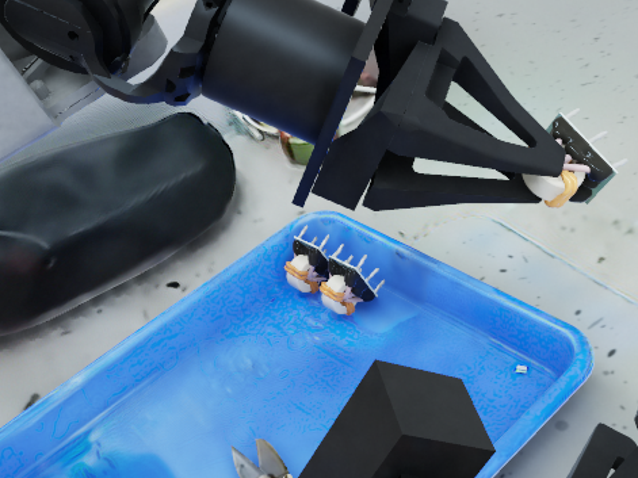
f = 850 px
the coil component at x=587, y=161–the snips at x=270, y=470 distance	24.7 cm
farthest of the snips at x=270, y=470 and the coil component at x=587, y=161	The snips
depth reading for the black bag at x=73, y=230	62.4 cm
viewer distance to point x=203, y=466	49.7 cm
the black bag at x=73, y=230 to point x=256, y=129 dist	23.8 cm
point x=553, y=356 distance to camera	48.8 cm
